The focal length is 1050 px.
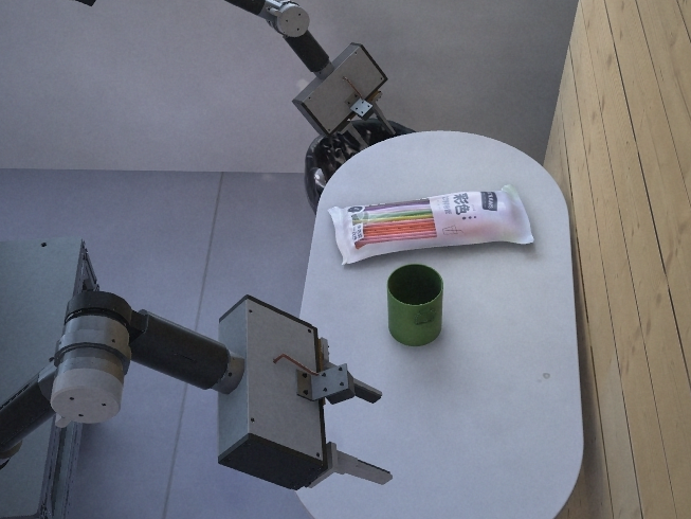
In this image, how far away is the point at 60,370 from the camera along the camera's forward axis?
780 mm

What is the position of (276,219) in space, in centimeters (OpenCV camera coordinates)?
(-14.7, -8.5, 224.2)

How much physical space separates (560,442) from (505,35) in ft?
3.113

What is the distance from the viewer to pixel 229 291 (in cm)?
211.1

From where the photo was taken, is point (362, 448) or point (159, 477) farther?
point (159, 477)

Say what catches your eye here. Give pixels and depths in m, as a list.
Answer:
- green cup [419,281]: 1.479 m

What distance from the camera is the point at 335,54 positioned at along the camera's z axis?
2.089 metres

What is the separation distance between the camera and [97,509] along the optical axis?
1.793 meters

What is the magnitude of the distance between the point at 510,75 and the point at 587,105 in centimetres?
54.4

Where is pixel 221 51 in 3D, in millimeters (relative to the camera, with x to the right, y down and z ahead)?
(-249, -418, 2104)

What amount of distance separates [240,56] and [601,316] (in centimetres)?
101.8

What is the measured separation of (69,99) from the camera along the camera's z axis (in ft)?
7.305

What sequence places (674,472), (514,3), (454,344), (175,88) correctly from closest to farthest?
(674,472)
(454,344)
(514,3)
(175,88)

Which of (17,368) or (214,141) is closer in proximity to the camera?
(17,368)

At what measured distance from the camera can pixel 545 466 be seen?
1.333 m

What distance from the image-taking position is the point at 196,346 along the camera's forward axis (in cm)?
86.0

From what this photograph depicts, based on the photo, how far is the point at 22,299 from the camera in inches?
63.74

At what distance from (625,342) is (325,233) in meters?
0.530
